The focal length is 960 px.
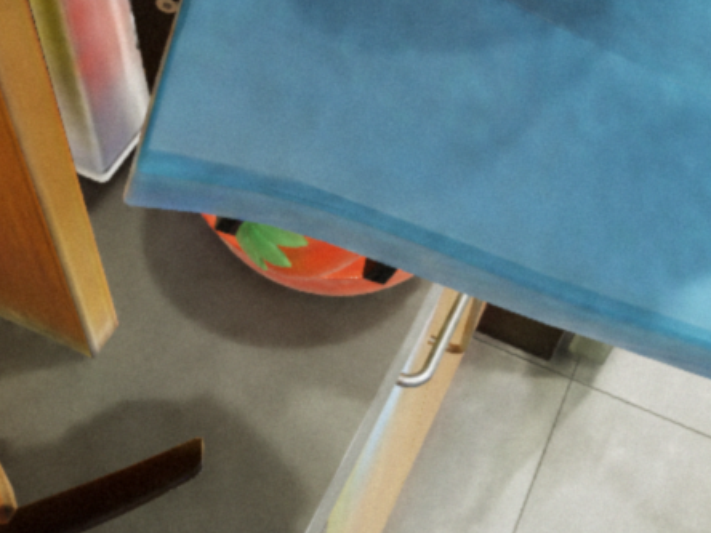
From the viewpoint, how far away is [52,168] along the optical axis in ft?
1.103

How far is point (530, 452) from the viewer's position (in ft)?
4.412

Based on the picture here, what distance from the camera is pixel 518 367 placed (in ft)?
4.663

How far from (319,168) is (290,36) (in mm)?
15

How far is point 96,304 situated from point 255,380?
0.246 ft

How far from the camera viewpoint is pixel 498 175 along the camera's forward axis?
11.6 cm

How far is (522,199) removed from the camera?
11.6 cm

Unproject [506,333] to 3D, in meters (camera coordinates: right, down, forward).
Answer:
(0.223, 0.099, 1.412)

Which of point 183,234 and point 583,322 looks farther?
point 183,234

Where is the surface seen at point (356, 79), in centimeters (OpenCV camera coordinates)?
(0.0, -2.2, 11.2)

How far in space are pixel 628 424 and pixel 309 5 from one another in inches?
53.28

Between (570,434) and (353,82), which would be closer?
(353,82)

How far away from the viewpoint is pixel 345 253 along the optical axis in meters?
0.295

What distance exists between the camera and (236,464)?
0.406 m

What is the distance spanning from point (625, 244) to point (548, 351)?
130.9 cm

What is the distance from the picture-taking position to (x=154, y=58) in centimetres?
23.0

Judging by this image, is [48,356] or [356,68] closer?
[356,68]
